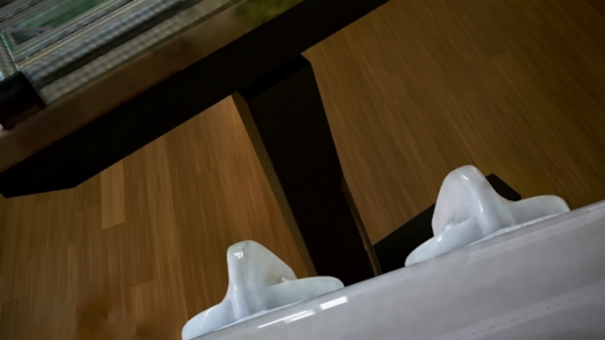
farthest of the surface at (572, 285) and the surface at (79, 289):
the surface at (79, 289)
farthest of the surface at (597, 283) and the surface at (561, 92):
the surface at (561, 92)
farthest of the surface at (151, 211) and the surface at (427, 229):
the surface at (151, 211)
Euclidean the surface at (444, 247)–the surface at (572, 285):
5.8 cm
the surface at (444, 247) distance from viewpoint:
17.5 cm
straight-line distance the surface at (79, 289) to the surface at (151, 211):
22.6 cm
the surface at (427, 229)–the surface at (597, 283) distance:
96.4 cm
